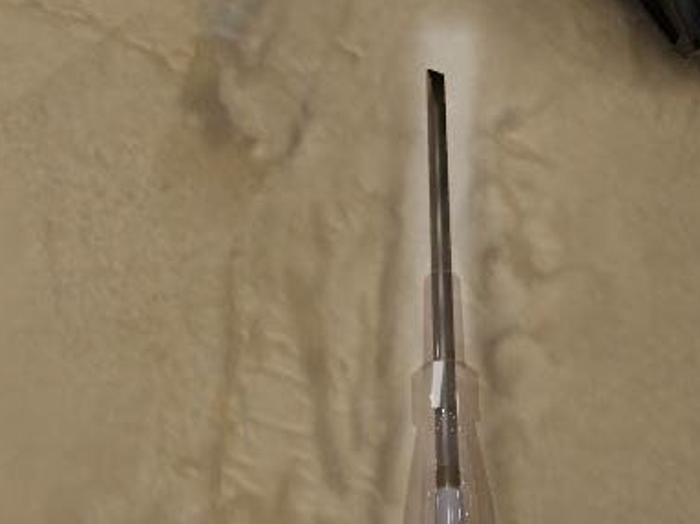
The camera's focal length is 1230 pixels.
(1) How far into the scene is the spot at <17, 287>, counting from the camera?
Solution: 0.235 metres or so.
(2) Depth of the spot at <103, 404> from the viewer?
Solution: It's 0.225 metres away.
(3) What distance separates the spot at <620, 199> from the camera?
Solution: The depth is 0.220 metres.
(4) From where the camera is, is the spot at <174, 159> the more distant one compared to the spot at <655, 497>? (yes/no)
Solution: yes
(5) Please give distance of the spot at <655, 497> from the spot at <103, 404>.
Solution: Close to 0.099 metres.
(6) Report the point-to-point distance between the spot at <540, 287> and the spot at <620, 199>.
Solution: Roughly 0.022 metres in a straight line.
